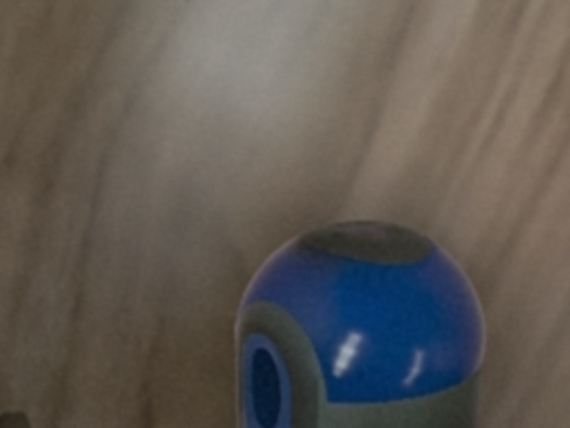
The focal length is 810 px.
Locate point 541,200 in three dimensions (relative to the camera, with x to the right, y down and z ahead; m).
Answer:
(0.040, -0.002, 0.122)

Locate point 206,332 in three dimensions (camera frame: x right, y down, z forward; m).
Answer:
(-0.013, 0.019, 0.133)

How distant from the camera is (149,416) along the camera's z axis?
137 millimetres

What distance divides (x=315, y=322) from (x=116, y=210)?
0.048 metres

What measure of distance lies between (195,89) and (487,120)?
4.4 centimetres

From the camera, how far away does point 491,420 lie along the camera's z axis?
130mm

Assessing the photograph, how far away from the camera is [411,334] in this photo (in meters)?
0.094

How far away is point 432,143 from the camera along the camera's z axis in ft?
0.400

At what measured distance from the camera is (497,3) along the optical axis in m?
0.117

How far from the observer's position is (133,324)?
0.439 feet

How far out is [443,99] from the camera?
12.0 centimetres

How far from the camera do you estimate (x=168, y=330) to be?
0.133 m

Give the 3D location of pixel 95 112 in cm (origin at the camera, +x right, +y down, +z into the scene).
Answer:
(-2.9, -1.5, 12.7)

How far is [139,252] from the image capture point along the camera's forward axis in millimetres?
131
